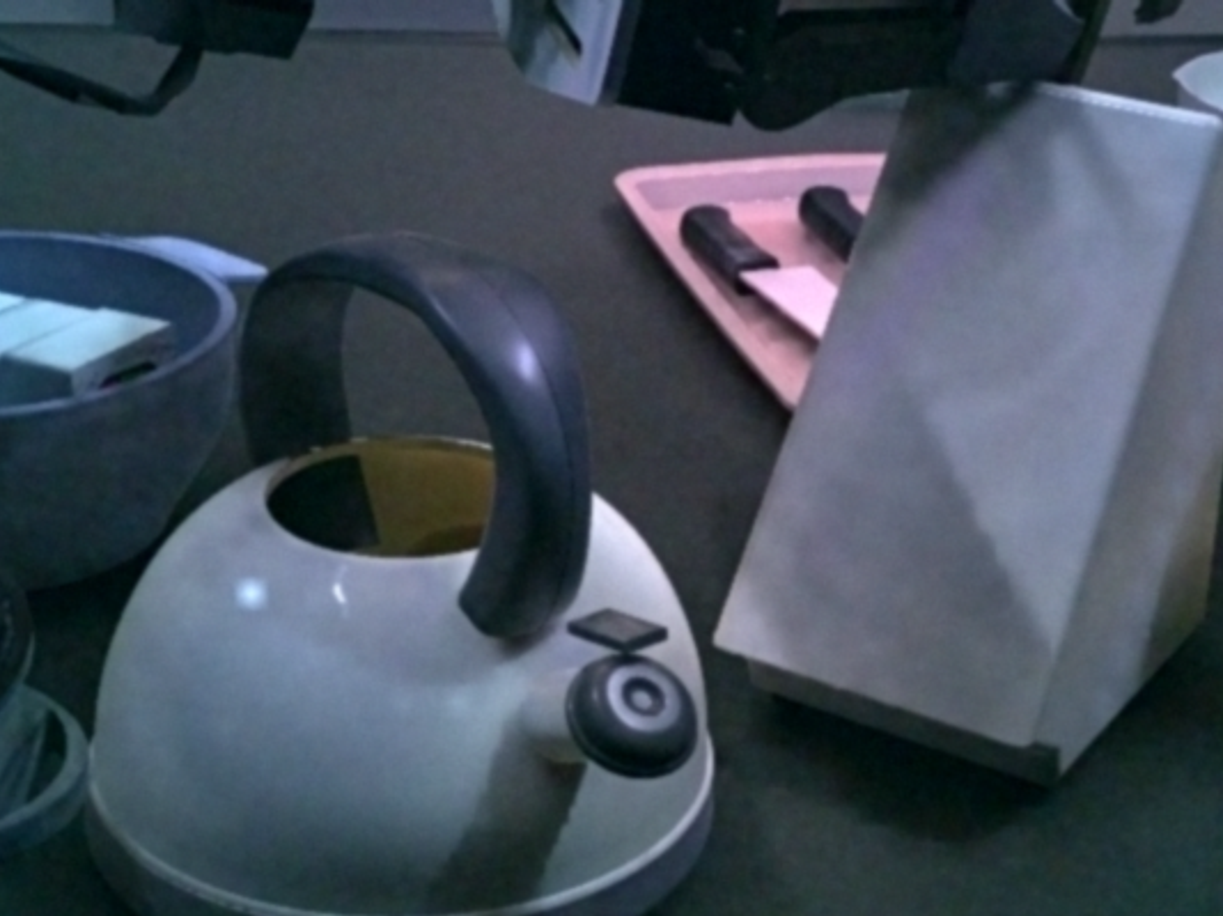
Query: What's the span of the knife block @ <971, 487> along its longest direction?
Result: Roughly 5.6 inches.
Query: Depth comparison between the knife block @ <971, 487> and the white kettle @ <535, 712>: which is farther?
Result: The knife block.
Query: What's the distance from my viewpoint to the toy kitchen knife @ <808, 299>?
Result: Roughly 30.2 inches.
